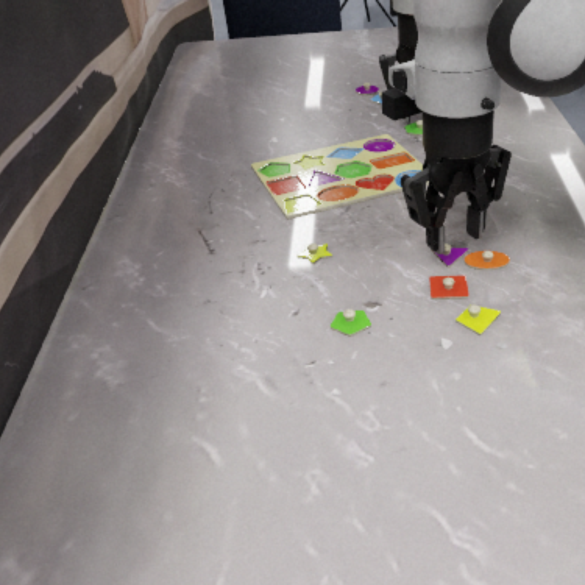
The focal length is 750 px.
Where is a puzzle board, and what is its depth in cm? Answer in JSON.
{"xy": [348, 173], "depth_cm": 108.7}
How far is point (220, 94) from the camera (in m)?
1.387
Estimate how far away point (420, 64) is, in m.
0.741
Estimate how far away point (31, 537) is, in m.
0.595
